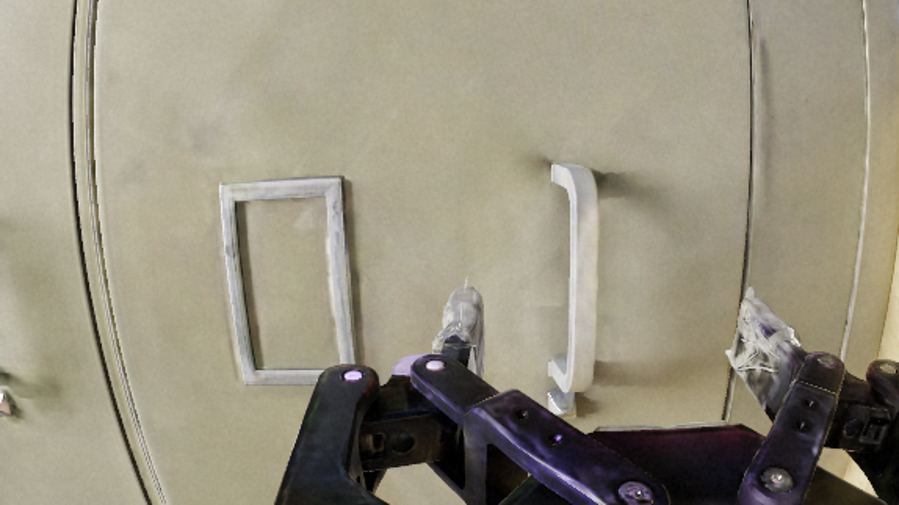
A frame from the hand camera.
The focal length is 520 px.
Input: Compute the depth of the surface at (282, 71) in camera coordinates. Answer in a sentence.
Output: The surface at (282, 71) lies at roughly 18.6 centimetres from the camera.
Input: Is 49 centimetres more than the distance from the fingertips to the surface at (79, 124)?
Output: Yes.
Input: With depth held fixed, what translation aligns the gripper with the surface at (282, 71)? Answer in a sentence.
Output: To center the surface at (282, 71) on the tool axis, the gripper moves 12.5 centimetres left and 8.3 centimetres up.
